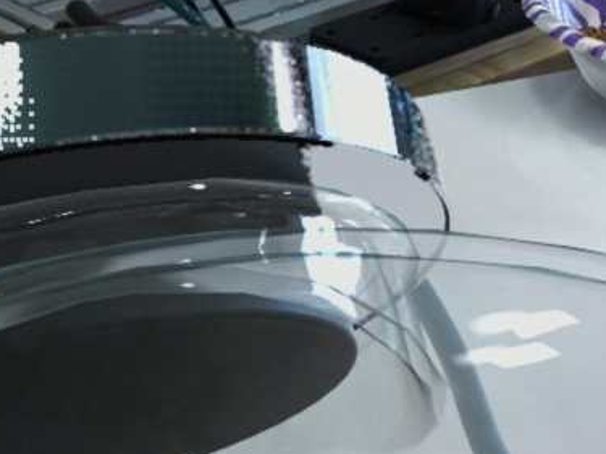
Estimate how far from the lens the dark teal cable located at (178, 8) is. Reply in plain English. -> Seen from the camera, the dark teal cable located at (178, 8) lies at a depth of 91.3 centimeters.
Find the depth of pixel (283, 102). Reply in plain English. -> Seen from the camera, pixel (283, 102) lies at a depth of 17.9 centimeters.
From where the camera is, is pixel (564, 107) the more distant one compared to pixel (375, 26)? -> no
Let me know the depth of pixel (123, 65). Reply in plain English. -> Measured from the camera, pixel (123, 65) is 17.0 centimeters away.
